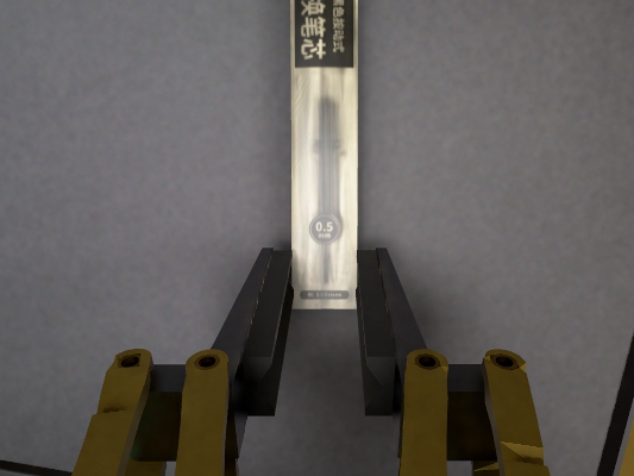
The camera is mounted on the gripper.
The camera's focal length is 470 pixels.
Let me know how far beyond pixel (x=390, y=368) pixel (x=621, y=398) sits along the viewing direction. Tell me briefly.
0.100 meters farther.
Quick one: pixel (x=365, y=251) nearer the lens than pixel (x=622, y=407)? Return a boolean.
true
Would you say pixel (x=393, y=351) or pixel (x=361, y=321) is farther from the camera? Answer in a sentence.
I think pixel (x=361, y=321).
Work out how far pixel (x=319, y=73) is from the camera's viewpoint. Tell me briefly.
Looks like 0.186 meters.
